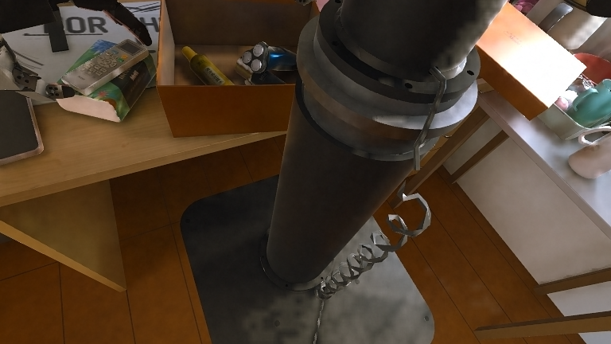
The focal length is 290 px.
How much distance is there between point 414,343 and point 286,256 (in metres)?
0.419

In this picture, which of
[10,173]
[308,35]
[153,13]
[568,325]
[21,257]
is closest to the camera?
[308,35]

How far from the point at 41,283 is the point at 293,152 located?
3.849ft

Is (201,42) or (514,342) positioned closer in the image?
(201,42)

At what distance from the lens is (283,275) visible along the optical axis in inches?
27.66

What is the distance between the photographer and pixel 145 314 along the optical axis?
3.234 feet

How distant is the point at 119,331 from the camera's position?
949 millimetres

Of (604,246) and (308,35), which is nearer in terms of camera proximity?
(308,35)

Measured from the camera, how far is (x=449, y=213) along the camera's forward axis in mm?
1428

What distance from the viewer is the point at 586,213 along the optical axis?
67.4cm

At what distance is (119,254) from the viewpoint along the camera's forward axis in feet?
3.468

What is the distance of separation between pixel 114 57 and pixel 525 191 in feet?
4.952

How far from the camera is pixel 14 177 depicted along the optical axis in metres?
0.418

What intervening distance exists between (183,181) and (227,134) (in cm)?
86.3

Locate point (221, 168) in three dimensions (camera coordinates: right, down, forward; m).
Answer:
(-0.395, -0.017, 1.345)

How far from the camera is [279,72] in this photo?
0.633 metres

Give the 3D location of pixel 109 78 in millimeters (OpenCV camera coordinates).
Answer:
(-322, -153, 469)
